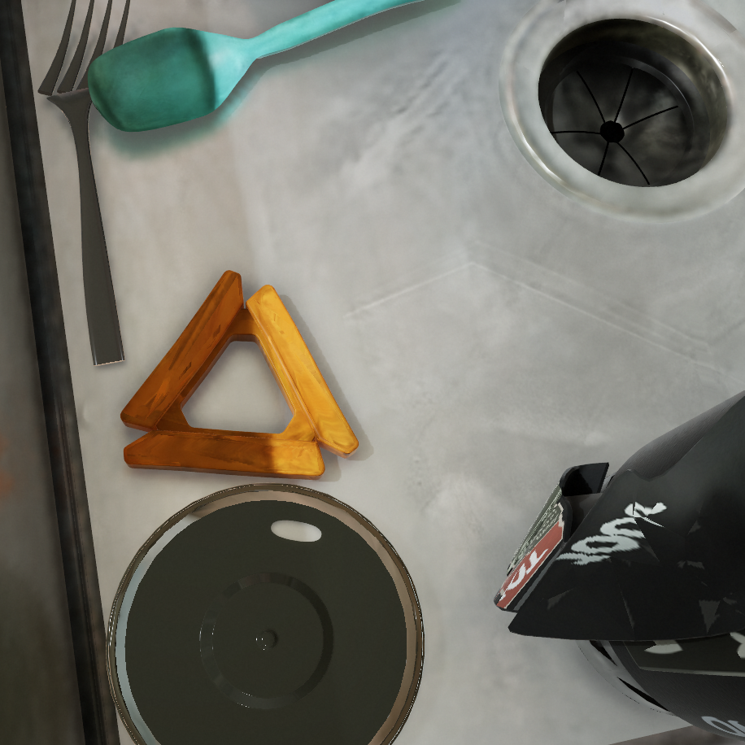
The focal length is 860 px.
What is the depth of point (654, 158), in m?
0.40
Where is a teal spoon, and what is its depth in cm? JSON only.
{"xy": [188, 70], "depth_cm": 36.5}
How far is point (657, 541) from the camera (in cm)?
20.1
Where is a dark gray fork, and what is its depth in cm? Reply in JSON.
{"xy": [100, 287], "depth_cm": 33.4}
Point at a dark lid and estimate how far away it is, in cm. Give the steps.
Pixel: (307, 636)
Opposite edges: (105, 646), (425, 646)
Size in pixels = 425 - 105 = 320 px
Actual size ≈ 11.0 cm
Depth = focal length × actual size / size in pixels = 860 × 11.0 / 320 = 29.6 cm
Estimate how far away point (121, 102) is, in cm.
35.9
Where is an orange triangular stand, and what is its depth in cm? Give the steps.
Pixel: (292, 355)
Opposite edges: (236, 474), (248, 299)
Size in pixels = √((248 - 236)² + (474 - 299)²) = 175 px
Actual size ≈ 6.9 cm
Depth = focal length × actual size / size in pixels = 860 × 6.9 / 175 = 33.9 cm
